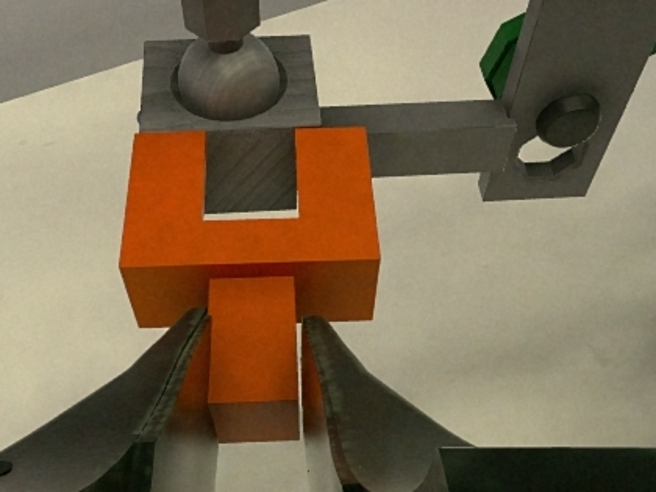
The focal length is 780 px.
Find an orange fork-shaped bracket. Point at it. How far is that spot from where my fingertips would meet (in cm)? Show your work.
Where the fingertips would meet: at (252, 309), depth: about 14.5 cm
Orange fork-shaped bracket: at (221, 261), depth: about 14.2 cm
Forward = object depth - fingertip depth = 14.2 - 14.5 = -0.3 cm
Right of the fingertips: about -0.6 cm
Down from the fingertips: about -0.9 cm
Straight-line distance = sqrt(forward^2 + right^2 + down^2) = sqrt((-0.3)^2 + (-0.6)^2 + (-0.9)^2) = 1.1 cm
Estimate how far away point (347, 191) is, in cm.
15.2
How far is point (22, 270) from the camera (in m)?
0.324
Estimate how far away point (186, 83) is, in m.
0.164
